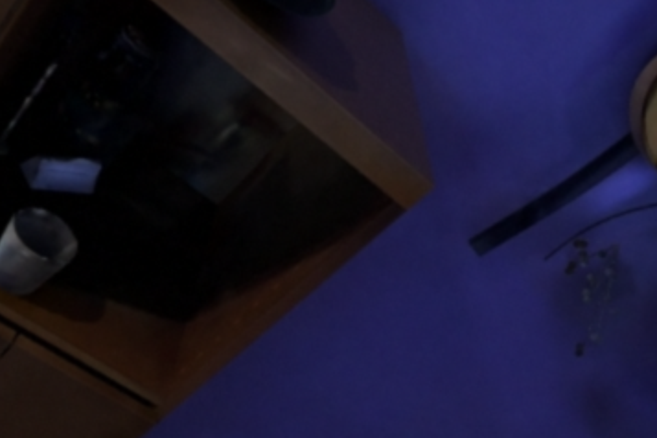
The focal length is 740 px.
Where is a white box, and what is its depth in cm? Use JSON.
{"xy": [43, 175], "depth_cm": 85.3}
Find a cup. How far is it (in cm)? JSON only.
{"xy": [50, 249], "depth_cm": 75.6}
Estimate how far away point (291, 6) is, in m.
0.58
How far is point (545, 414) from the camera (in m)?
1.39
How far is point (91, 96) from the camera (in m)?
0.88
